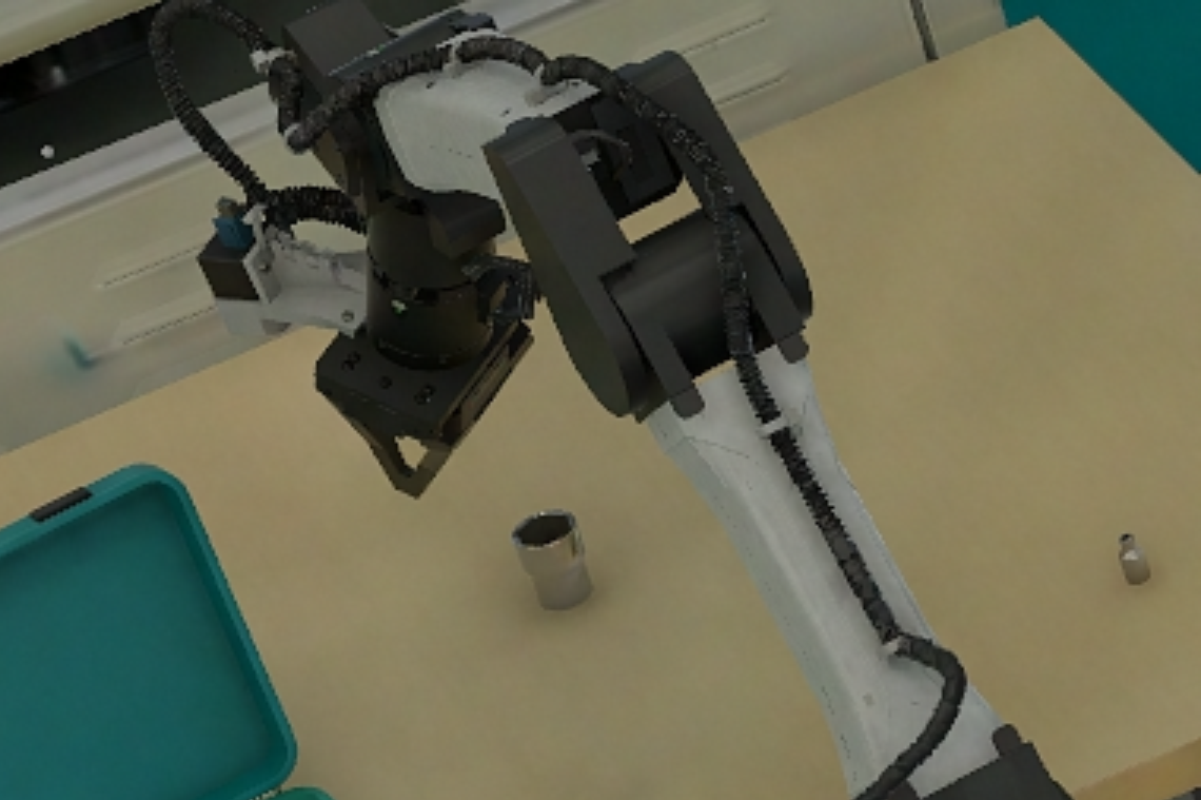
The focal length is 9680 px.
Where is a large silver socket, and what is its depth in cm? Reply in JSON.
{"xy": [560, 558], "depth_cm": 448.6}
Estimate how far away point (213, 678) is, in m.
4.41
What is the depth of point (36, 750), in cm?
439.2
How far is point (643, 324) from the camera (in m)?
3.98
